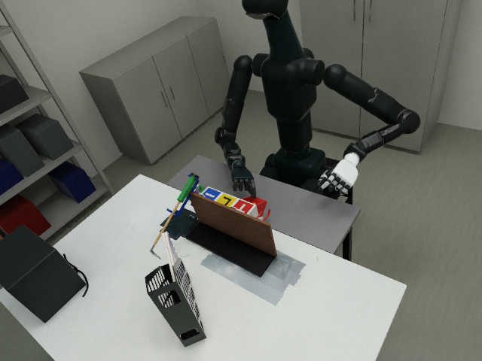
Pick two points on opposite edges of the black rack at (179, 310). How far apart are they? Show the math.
Actual size ≈ 26.7 cm
Endpoints: (160, 266), (193, 343)
Apparent size = √((193 - 160)² + (343 - 266)²) = 84 px
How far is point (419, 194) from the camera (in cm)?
230.4
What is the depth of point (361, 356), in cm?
96.4
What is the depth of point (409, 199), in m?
2.287
